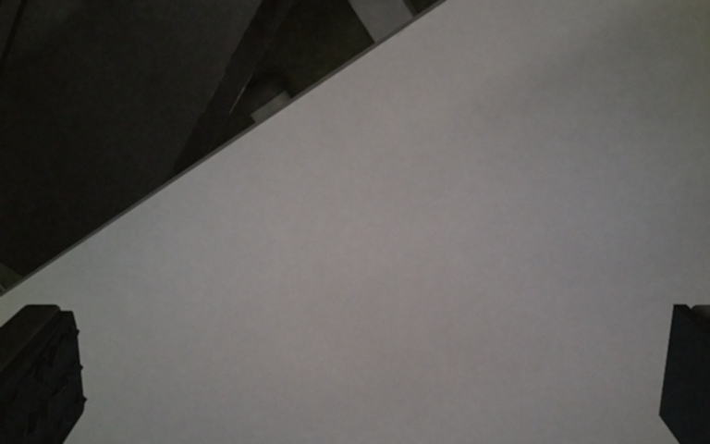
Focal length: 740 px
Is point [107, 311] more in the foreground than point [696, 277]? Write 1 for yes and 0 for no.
0
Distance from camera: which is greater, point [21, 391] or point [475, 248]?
point [475, 248]
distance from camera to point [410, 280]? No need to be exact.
41 centimeters
